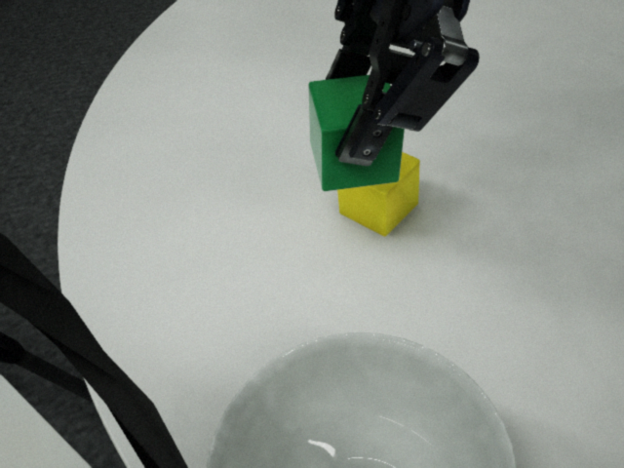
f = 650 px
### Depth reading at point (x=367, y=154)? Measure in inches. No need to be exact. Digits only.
15

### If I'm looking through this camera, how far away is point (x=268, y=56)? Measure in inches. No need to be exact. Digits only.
29

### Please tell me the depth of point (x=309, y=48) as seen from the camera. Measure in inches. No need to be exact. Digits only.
29

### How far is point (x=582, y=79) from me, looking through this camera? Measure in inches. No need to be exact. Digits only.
26

